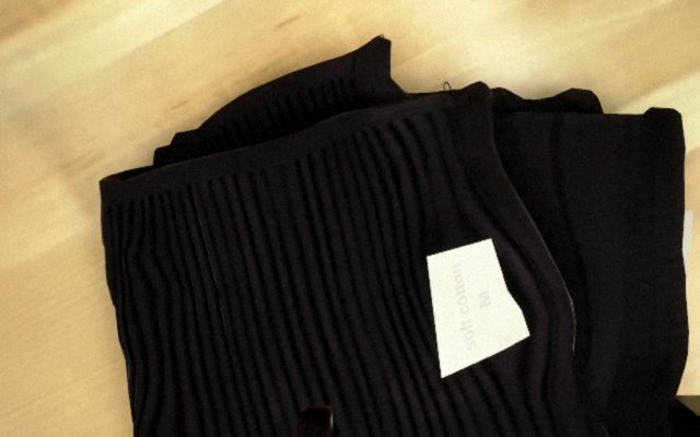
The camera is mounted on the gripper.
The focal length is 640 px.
[INFO] end effector move to the surface at (500, 283) (L/R, U/D, F/B): 2 centimeters to the right, 2 centimeters up, 6 centimeters forward
[INFO] hand-cam up/down offset from the gripper's centerline to the surface at (464, 24): 11 centimeters up
[INFO] fingertip-to-surface at (42, 337) lateral offset: 16 centimeters to the left
[INFO] the surface at (464, 24) depth value: 25 centimeters
[INFO] approach-axis distance from fingertips to the surface at (42, 337): 10 centimeters
